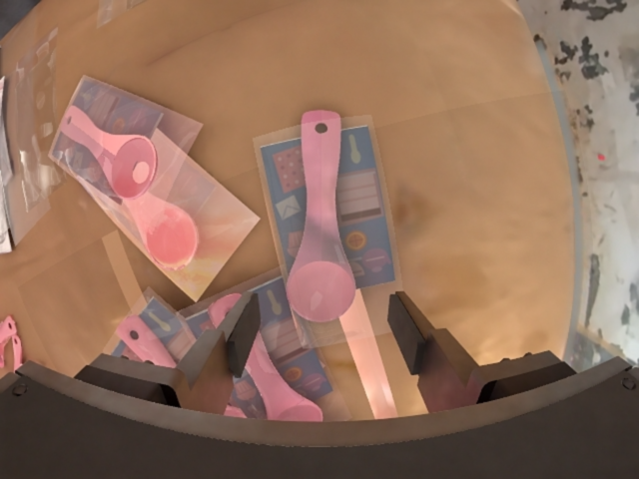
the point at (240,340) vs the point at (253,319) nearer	The point at (240,340)
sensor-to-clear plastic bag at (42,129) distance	14.3 cm
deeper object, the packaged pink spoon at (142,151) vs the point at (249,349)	The packaged pink spoon at (142,151)
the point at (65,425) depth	2.8 cm
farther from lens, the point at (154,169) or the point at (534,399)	The point at (154,169)
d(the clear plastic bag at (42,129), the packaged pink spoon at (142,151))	13.2 cm
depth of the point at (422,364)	8.7 cm
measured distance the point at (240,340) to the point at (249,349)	1.4 cm
